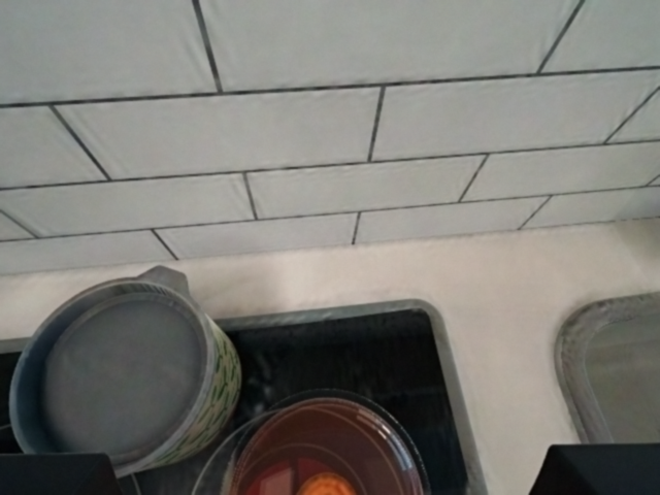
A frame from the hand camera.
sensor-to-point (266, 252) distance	21.0cm
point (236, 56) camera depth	10.1cm
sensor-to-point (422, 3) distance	9.4cm
